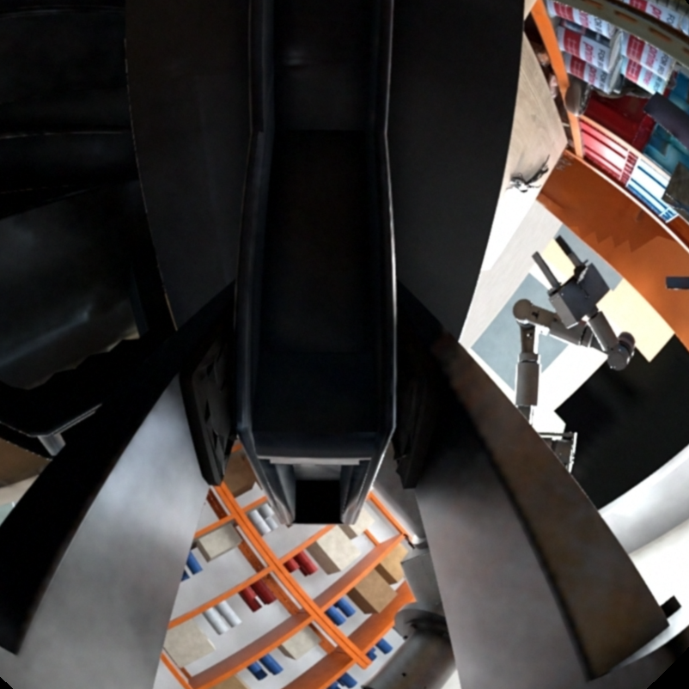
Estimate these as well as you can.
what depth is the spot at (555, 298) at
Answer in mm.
roughly 637 mm
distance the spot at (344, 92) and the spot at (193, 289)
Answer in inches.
roughly 3.1 in
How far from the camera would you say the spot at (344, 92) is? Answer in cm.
roughly 6.4 cm
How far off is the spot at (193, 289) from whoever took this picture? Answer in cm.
roughly 10.5 cm
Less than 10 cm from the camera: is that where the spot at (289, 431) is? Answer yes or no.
yes
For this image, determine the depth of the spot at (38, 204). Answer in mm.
roughly 76 mm
